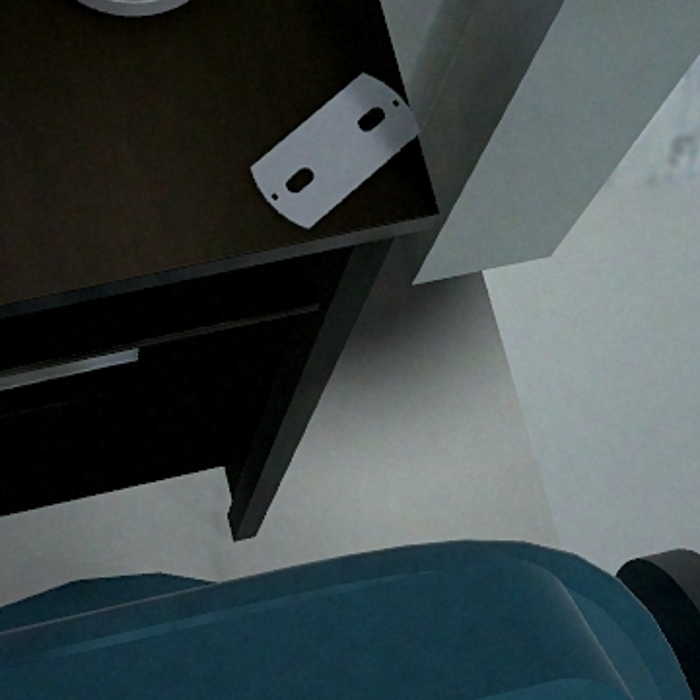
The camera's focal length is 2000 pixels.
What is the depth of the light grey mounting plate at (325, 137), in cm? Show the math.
Actual size ≈ 8.9 cm
Edges: (270, 205), (398, 96)
Apparent size = √((398 - 270)² + (205 - 96)²) = 168 px
Distance = focal length · actual size / apparent size = 2000 · 8.9 / 168 = 106.0 cm
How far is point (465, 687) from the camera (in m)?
0.37
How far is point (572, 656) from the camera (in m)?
0.38
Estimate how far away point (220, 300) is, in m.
1.24
